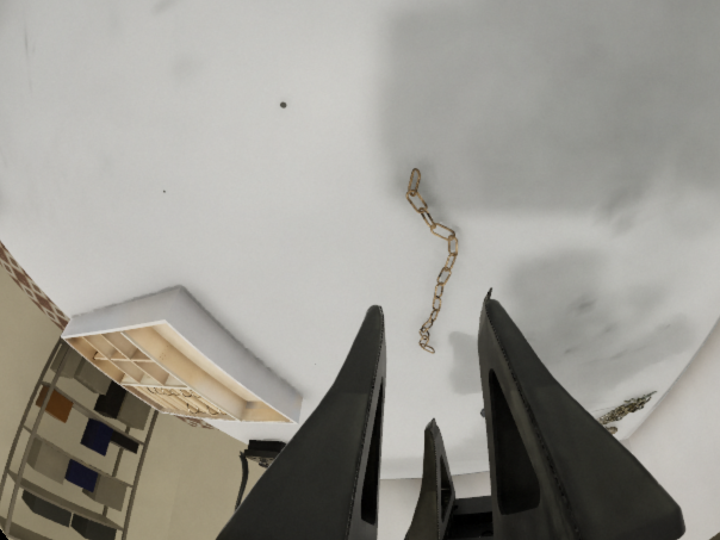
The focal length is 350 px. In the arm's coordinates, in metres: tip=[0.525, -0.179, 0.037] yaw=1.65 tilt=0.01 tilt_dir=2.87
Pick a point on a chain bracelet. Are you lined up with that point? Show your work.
Chain bracelet: at (415, 192)
Going straight down, the gripper lands at: (426, 210)
Error right in the picture: about -0.004 m
Error up in the picture: about 0.009 m
Picture right, in the arm's axes = (cos(yaw), sin(yaw)) = (cos(1.65), sin(1.65)) = (-0.079, 0.997)
Picture up, in the arm's axes = (-sin(yaw), cos(yaw)) = (-0.997, -0.079)
Move = error right * picture right + error up * picture up = -0.004 * (-0.079, 0.997) + 0.009 * (-0.997, -0.079) = (-0.009, -0.005) m
Target = tip + move = (0.525, -0.179) + (-0.009, -0.005) = (0.516, -0.184) m
Distance to move = sqrt((-0.009)^2 + (-0.005)^2) = 0.010 m
Lined up (within 0.02 m)? 0.010 < 0.02, so yes
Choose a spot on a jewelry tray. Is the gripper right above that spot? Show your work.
Jewelry tray: at (202, 361)
Going straight down, the gripper lands at: (426, 210)
Error right in the picture: about -0.177 m
Error up in the picture: about -0.152 m
Picture right, in the arm's axes = (cos(yaw), sin(yaw)) = (cos(1.65), sin(1.65)) = (-0.079, 0.997)
Picture up, in the arm's axes = (-sin(yaw), cos(yaw)) = (-0.997, -0.079)
Move = error right * picture right + error up * picture up = -0.177 * (-0.079, 0.997) + (-0.152) * (-0.997, -0.079) = (0.166, -0.164) m
Target = tip + move = (0.525, -0.179) + (0.166, -0.164) = (0.691, -0.343) m
Distance to move = sqrt(0.166^2 + (-0.164)^2) = 0.233 m
Lined up (within 0.02 m)? 0.233 >= 0.02, so no
